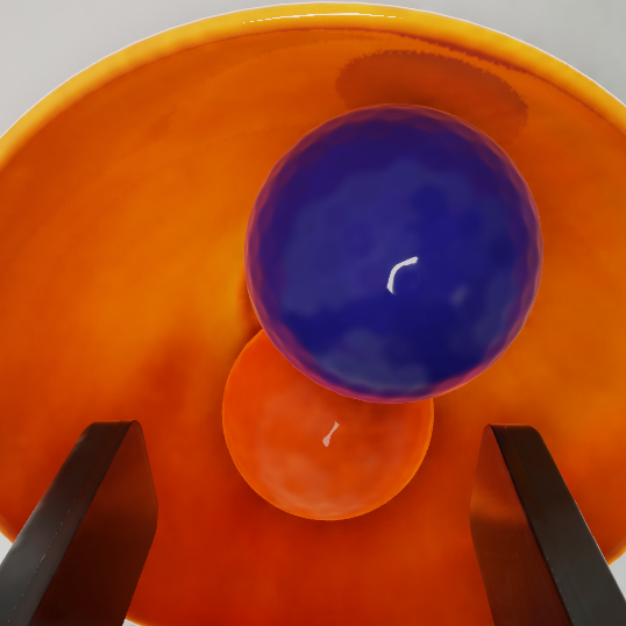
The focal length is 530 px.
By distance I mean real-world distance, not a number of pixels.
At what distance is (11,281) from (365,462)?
0.06 meters

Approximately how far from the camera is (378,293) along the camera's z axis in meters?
0.06

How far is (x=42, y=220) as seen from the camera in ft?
0.25

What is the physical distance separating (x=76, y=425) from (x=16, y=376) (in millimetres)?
17

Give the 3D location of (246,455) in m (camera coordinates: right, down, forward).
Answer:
(-0.012, 0.025, 0.094)

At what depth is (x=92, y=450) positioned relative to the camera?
0.07 meters

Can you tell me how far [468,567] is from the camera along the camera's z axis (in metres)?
0.11

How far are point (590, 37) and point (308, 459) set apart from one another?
0.09 m

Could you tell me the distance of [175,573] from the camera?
109mm

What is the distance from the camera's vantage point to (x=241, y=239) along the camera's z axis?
0.11m

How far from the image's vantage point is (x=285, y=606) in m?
0.11

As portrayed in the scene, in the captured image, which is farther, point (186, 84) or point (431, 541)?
point (431, 541)

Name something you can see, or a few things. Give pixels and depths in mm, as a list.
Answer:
- blue ball [421,303]: 58 mm

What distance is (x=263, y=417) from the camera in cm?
9.0

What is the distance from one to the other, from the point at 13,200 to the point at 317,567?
3.75 inches

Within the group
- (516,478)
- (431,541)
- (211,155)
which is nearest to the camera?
(516,478)

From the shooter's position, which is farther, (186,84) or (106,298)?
(106,298)

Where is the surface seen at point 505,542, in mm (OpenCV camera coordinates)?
(24, 28, 63)
